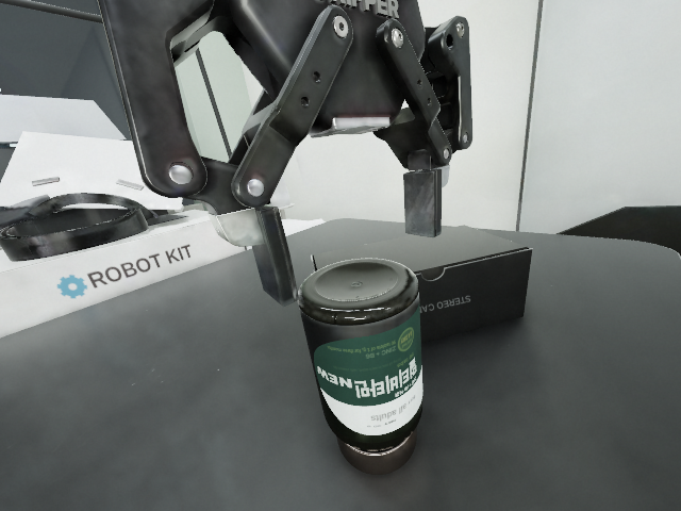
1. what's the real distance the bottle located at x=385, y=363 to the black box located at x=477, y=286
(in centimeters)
~16.1 cm.
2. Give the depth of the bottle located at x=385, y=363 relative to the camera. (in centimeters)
~11.6 cm.
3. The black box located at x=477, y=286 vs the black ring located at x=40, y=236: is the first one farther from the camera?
No.
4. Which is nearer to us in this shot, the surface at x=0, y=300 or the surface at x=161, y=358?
The surface at x=161, y=358.
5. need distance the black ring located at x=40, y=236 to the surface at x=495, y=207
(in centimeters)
~151.9 cm.
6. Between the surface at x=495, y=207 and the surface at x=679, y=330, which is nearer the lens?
The surface at x=679, y=330.
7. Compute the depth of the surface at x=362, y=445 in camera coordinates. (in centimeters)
~13.6 cm.
